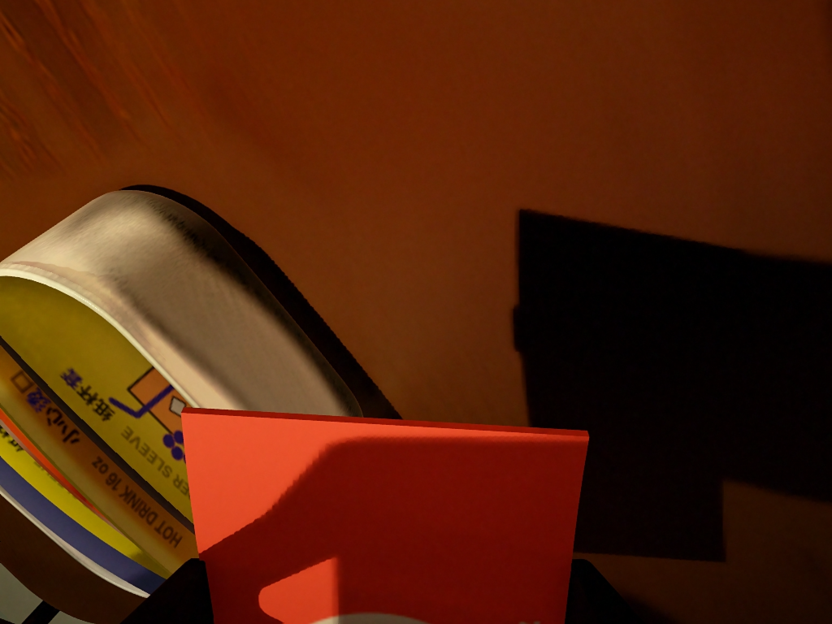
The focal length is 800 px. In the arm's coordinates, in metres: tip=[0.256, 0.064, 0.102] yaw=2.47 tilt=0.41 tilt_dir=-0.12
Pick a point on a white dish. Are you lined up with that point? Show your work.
White dish: pixel (173, 266)
Going straight down, the gripper lands at: (533, 256)
Gap right in the image ≈ -0.091 m
Gap up in the image ≈ -0.008 m
Image right, in the arm's axes = (cos(yaw), sin(yaw)) = (cos(2.47), sin(2.47)) = (-0.783, 0.622)
Image up, in the arm's axes = (-sin(yaw), cos(yaw)) = (-0.622, -0.783)
Move = gap right × image right + gap up × image up = -0.091 × (-0.783, 0.622) + (-0.008) × (-0.622, -0.783) = (0.076, -0.050) m
Goal = tip + move = (0.256, 0.064) + (0.076, -0.050) = (0.332, 0.014) m
Length of the move = √(0.076² + (-0.050)²) = 0.091 m
Lined up (within 0.02 m)? 0.091 ≥ 0.02, so no
